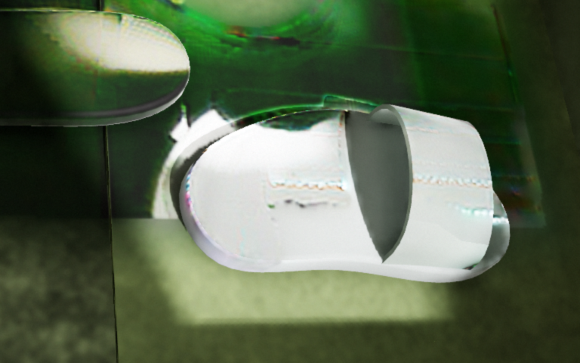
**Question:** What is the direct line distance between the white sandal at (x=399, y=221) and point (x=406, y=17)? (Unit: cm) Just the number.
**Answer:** 17.2

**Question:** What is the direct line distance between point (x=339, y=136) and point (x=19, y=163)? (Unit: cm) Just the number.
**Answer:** 19.2

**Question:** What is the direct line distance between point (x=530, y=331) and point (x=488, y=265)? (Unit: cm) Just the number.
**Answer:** 5.2

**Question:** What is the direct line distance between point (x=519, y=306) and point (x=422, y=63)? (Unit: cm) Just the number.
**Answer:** 17.8

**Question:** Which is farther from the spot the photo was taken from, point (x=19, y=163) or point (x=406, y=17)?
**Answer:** point (x=406, y=17)

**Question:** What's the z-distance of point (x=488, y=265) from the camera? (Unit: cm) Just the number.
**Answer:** 65.5

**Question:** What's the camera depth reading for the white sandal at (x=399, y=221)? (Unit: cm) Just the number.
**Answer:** 64.2

